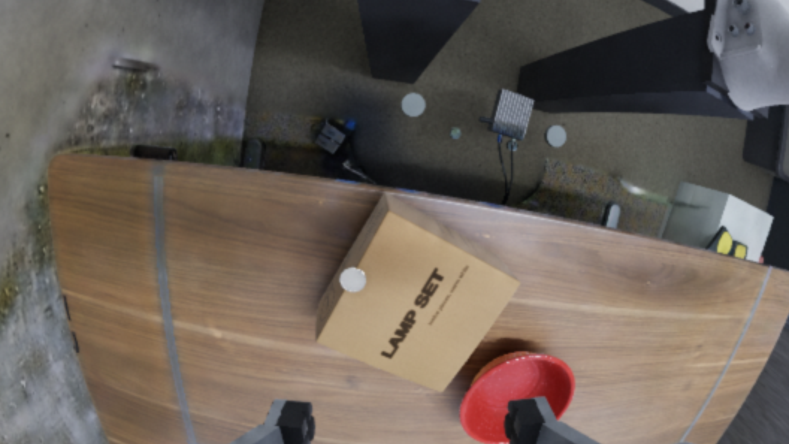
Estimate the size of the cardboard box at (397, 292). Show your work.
True size ≈ 16.4 cm
Opposite edges: (343, 261), (480, 340)
Size in the image = √((480 − 343)² + (340 − 261)²) = 158 px
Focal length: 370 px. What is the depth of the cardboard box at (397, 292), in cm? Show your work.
Distance = focal length × true size ÷ size in the image = 370 × 16.4 ÷ 158 = 38.4 cm
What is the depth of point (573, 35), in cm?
111.6
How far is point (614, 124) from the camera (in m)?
1.224
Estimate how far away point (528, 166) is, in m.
1.266
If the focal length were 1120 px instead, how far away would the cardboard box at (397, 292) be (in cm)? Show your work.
Distance = focal length × true size ÷ size in the image = 1120 × 16.4 ÷ 158 = 116.3 cm
